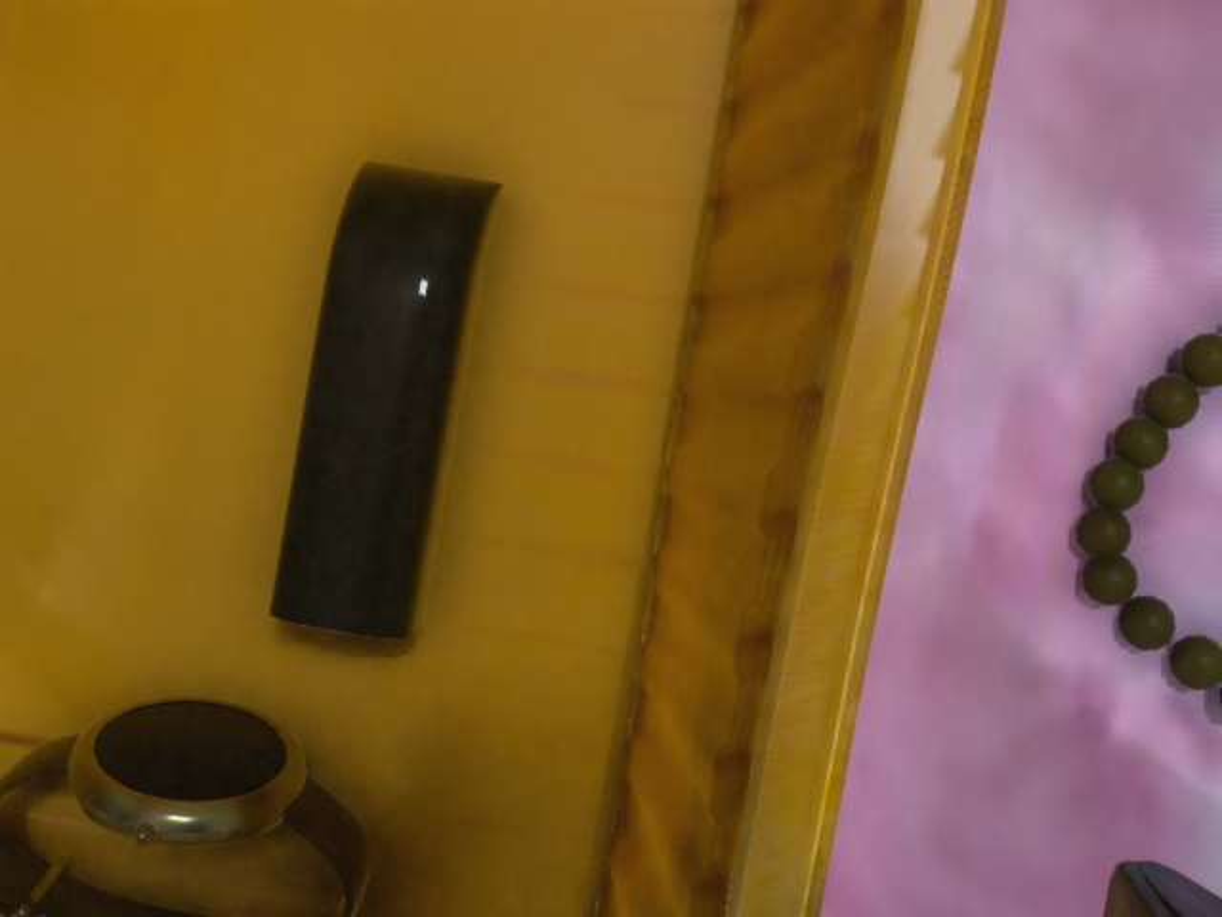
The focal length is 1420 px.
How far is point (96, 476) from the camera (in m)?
0.232
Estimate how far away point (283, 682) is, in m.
0.231
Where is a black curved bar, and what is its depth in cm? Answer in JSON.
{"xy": [419, 255], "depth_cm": 20.5}
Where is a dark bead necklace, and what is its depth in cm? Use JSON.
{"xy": [1129, 438], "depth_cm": 22.1}
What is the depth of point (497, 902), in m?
0.231
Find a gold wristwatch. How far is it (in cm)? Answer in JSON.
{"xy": [222, 772], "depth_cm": 21.0}
